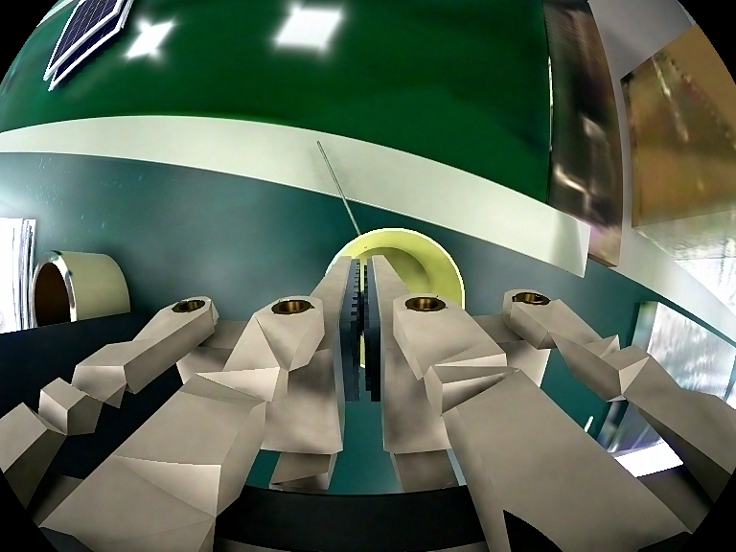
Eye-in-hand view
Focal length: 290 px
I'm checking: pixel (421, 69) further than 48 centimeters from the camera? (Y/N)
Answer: N.
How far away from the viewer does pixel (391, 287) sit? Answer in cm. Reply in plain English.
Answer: Pixel (391, 287) sits about 6.6 centimeters away.
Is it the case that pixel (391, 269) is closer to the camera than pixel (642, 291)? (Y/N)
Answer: Y.
